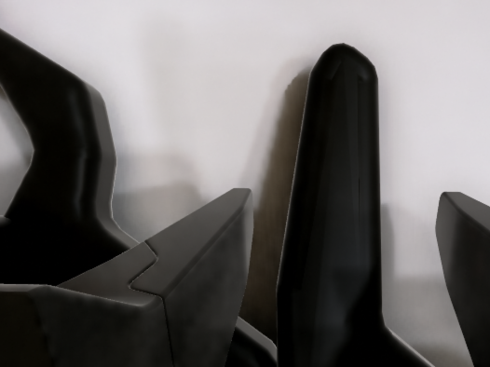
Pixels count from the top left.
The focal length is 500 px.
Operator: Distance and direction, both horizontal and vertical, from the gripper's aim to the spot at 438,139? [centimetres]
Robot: 2.7 to the right and 0.6 up
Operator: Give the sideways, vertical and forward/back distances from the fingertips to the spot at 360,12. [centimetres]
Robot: 0.6 to the right, 3.7 up and 4.9 forward
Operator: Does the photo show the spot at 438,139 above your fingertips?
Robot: yes
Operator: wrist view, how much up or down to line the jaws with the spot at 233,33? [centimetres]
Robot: 3.2 up
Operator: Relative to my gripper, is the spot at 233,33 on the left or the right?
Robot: left
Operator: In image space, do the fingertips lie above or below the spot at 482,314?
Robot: above
